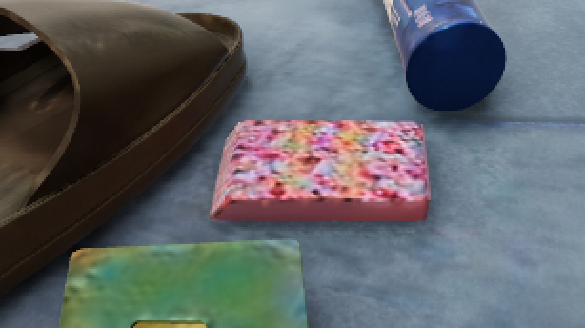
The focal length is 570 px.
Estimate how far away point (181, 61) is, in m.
0.280
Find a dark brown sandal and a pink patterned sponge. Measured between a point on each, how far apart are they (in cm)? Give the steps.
Dark brown sandal: at (126, 111), depth ≈ 25.2 cm
Pink patterned sponge: at (366, 163), depth ≈ 27.3 cm
Difference across the image ≈ 11.0 cm
Depth difference = 27.3 − 25.2 = 2.1 cm
Distance = √(difference across the image² + depth difference²) = √(11.0² + 2.1²) = 11.2 cm
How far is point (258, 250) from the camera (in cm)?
21.2
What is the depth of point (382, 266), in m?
0.246
